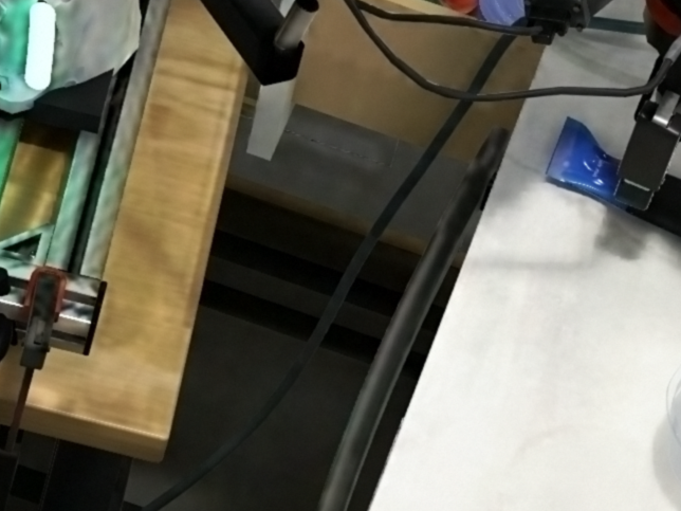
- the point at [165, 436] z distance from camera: 2.38 metres
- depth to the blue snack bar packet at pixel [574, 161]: 2.32 metres
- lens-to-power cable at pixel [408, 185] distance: 2.54 metres
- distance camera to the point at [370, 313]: 3.45 metres
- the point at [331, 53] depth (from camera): 2.58 metres
